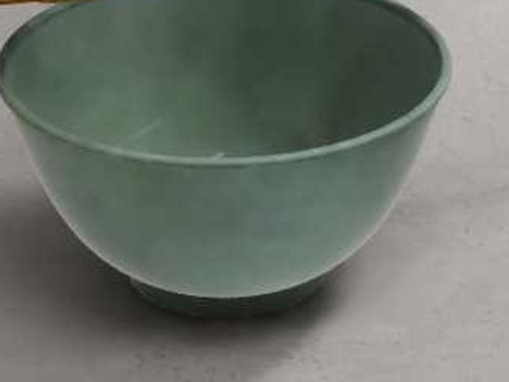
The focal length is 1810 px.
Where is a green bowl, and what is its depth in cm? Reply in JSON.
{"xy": [223, 146], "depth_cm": 73.8}
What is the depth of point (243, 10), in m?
0.739
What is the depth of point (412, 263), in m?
0.698
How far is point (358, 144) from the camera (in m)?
0.600
